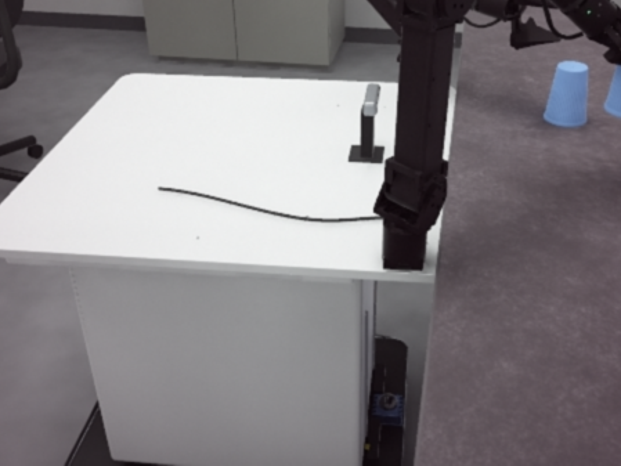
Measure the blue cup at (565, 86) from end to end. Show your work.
True size ≈ 12.1 cm
Edge pixels: (564, 127), (567, 61)
Size in the image = √((567 - 564)² + (127 - 61)²) = 66 px
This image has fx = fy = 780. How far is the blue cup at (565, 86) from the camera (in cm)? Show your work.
Distance = focal length × true size / size in the image = 780 × 12.1 / 66 = 143.0 cm
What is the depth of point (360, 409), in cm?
139.5
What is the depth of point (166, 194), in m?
1.240
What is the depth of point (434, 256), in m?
1.087
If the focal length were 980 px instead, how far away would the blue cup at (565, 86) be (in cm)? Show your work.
Distance = focal length × true size / size in the image = 980 × 12.1 / 66 = 179.7 cm
